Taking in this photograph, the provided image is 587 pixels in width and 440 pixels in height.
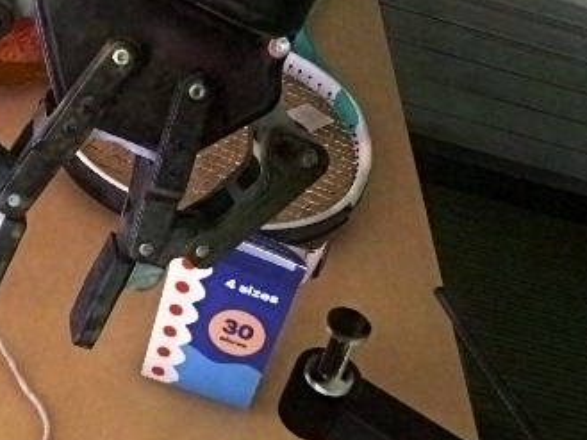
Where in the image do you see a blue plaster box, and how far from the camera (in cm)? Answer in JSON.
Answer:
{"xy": [222, 325], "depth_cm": 49.3}

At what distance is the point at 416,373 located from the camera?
1.985 ft

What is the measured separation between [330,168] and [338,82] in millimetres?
152

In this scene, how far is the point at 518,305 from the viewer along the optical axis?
2120 mm

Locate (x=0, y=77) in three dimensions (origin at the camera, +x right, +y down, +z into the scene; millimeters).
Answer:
(-244, -119, 715)

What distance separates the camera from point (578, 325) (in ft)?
7.00

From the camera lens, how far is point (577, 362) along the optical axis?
2.01 meters

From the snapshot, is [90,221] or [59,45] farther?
[90,221]

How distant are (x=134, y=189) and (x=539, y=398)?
5.616 ft

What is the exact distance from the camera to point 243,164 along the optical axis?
31.1 cm

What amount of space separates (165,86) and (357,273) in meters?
0.42

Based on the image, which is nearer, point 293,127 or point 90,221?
point 293,127

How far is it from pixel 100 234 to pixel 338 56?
475 millimetres

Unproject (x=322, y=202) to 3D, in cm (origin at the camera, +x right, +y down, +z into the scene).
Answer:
(2.3, -1.5, 74.4)

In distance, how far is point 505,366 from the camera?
1.92m

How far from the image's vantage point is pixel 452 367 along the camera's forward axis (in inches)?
24.47

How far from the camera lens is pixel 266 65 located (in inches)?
10.88

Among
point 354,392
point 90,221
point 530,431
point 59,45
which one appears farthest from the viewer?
point 90,221
